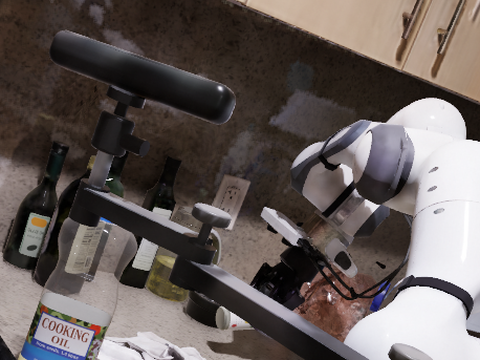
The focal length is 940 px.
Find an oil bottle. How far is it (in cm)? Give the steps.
Pixel: (90, 295)
Edges: (42, 289), (113, 315)
Span in the image = √((113 - 42)² + (315 - 289)²) = 76 px
Physical span ≈ 10.1 cm
Distance from the camera = focal length × physical span / span in the image = 940 × 10.1 / 76 = 124.9 cm
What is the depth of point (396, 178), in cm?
114.0
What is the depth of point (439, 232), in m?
1.03
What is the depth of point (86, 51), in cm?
77.5
